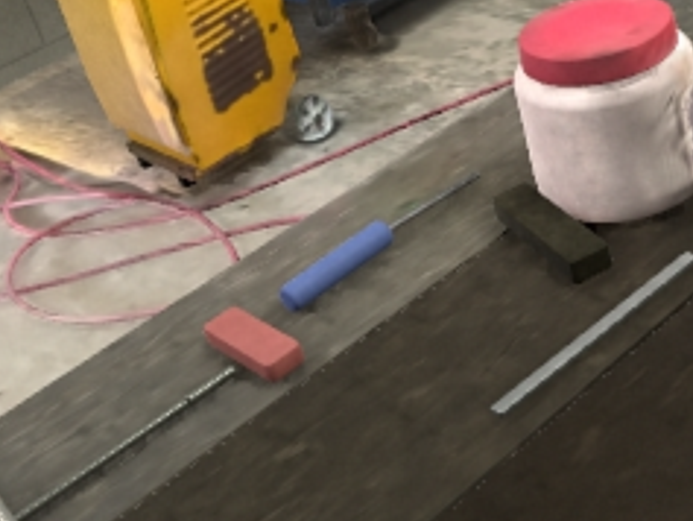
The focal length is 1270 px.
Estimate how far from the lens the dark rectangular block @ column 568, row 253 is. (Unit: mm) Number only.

760

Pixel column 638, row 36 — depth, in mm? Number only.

742

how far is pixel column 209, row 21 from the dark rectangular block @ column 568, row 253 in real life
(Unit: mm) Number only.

2099

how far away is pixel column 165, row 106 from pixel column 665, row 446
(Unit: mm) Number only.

2230

